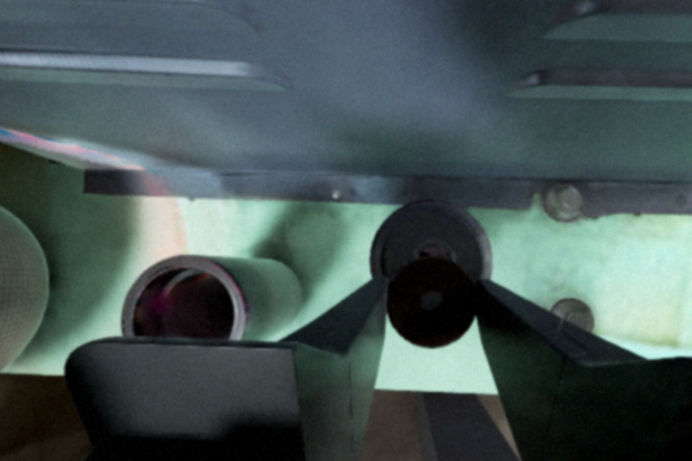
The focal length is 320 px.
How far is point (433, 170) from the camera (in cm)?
21.8
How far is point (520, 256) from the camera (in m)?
0.23
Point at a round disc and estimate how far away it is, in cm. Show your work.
Location: (409, 312)
Opposite edges: (431, 256), (431, 348)
Size in pixels = 348 - 256 = 92 px
True size: about 3.1 cm
Distance from the camera = focal length * true size / size in pixels = 320 * 3.1 / 92 = 10.8 cm
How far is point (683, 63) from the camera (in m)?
0.11
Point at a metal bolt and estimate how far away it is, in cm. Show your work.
Location: (558, 204)
Opposite edges: (548, 189), (577, 218)
Size in pixels = sqrt((577 - 548)^2 + (218 - 189)^2) = 41 px
True size: about 2.8 cm
Distance from the camera = focal length * true size / size in pixels = 320 * 2.8 / 41 = 21.9 cm
